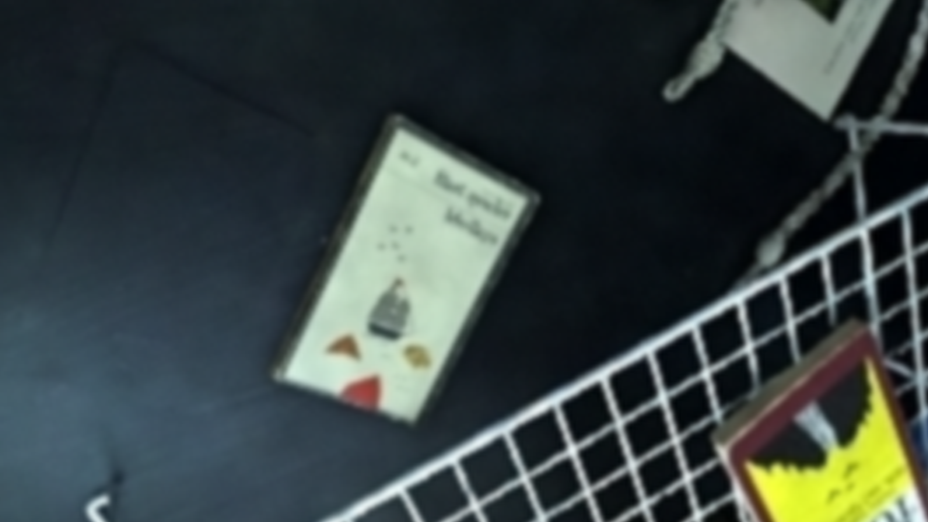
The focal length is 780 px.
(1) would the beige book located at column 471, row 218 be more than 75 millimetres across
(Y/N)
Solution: Y
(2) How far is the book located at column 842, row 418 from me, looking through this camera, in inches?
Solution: 16.4 inches
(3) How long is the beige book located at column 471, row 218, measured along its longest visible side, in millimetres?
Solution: 175 millimetres
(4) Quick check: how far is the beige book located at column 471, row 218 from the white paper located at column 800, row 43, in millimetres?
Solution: 285 millimetres
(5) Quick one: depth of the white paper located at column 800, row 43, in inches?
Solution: 22.3 inches
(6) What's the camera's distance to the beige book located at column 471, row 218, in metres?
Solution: 0.497 metres
